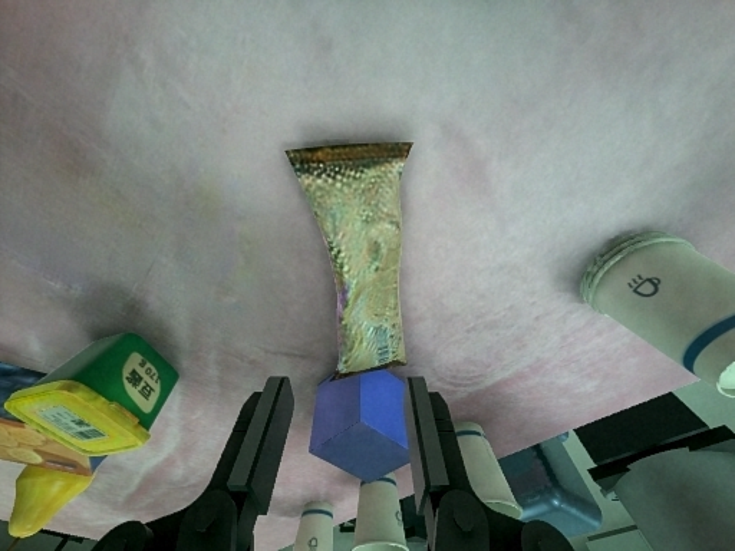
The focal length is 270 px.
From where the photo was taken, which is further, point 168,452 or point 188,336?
point 168,452

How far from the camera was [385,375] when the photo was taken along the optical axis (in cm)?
27.5

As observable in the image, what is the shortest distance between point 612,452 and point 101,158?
65.3 cm

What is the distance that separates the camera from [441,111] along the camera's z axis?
0.16 meters

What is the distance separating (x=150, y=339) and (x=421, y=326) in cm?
26.3

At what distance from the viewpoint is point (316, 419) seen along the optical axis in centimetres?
25.7

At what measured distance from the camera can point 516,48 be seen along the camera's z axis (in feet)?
0.48

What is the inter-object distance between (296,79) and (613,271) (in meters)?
0.25

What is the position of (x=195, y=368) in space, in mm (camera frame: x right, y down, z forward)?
(-181, 98, 285)

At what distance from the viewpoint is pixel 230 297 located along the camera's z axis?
23.6 centimetres

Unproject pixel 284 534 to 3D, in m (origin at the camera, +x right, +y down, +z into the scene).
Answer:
(-0.168, 0.527, 0.549)

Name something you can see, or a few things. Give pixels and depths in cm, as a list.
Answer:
- white paper cup [315,538]: 41.7 cm
- green tub [147,385]: 25.0 cm
- snack packet [369,339]: 20.8 cm

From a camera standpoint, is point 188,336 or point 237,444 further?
point 188,336

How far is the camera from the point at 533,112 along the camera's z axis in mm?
162

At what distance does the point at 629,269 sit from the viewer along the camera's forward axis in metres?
0.19

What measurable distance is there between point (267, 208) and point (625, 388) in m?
0.41

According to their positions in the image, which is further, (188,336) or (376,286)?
(188,336)

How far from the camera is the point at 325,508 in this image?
0.46 m
